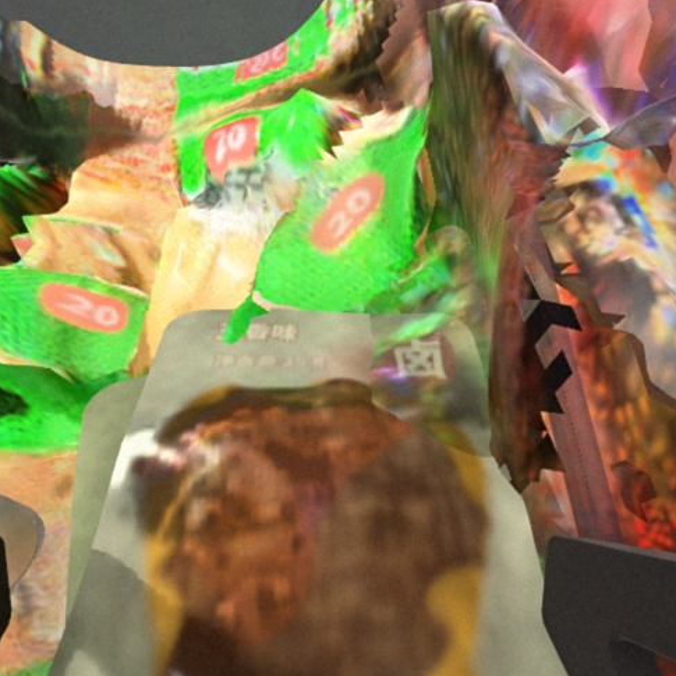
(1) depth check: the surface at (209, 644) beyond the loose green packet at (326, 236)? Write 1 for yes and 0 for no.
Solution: 0
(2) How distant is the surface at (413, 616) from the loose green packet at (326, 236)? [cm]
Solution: ~9.4 centimeters
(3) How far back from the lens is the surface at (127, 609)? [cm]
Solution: ~6.5 centimeters
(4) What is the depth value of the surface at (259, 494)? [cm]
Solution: ~7.7 centimeters
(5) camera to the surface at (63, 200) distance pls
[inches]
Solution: ~7.1 inches
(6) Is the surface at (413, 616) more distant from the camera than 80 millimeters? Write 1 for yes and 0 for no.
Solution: 0
